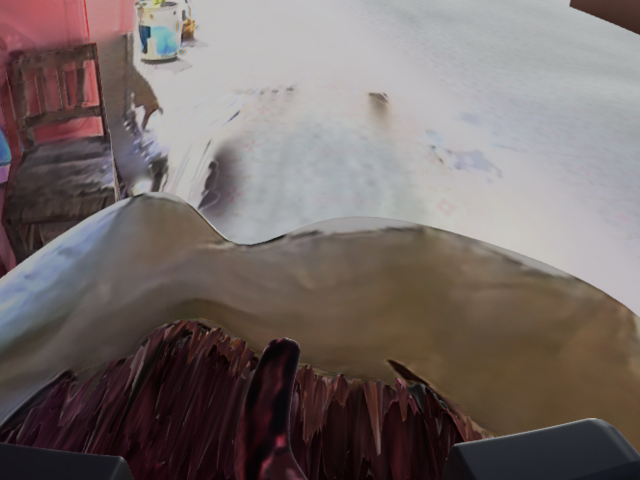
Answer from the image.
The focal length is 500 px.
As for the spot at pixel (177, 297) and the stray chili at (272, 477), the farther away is the spot at pixel (177, 297).
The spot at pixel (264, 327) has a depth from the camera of 13 inches.
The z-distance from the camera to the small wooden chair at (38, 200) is 42 inches.
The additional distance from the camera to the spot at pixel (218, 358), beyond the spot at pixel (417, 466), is 3 inches.
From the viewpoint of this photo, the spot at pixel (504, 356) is 10 inches away.
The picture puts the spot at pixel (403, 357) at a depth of 12 inches.
